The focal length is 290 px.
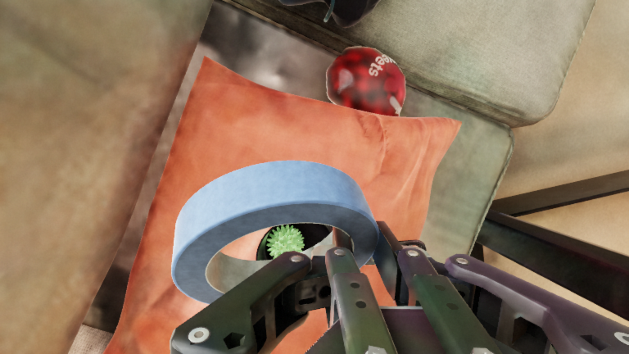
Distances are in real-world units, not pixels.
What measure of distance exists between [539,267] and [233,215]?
0.727 meters

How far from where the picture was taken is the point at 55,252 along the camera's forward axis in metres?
0.269

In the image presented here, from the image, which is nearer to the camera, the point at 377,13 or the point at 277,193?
the point at 277,193

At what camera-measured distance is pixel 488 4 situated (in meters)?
0.447

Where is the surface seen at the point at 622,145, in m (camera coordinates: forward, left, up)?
(1.011, -1.079, 0.110)

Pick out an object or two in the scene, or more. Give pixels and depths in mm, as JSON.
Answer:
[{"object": "green spiky ball", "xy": [286, 235], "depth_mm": 288}, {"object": "blue tape", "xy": [277, 183], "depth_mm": 119}]

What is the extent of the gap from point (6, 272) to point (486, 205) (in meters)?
0.642

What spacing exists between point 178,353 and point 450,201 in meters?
0.518

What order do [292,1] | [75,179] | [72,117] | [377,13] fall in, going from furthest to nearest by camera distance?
1. [377,13]
2. [292,1]
3. [75,179]
4. [72,117]

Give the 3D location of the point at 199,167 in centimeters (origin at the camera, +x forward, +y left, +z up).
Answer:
(32.5, 13.0, 1.1)

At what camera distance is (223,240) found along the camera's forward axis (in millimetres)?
122

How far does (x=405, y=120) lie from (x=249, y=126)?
0.190 m

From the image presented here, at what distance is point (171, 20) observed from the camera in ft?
0.981

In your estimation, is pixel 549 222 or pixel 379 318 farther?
pixel 549 222

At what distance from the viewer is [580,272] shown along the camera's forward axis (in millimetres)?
518

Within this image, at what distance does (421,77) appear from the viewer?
46.7 centimetres

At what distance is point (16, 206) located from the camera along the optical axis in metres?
0.230

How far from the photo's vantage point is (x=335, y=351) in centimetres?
7.6
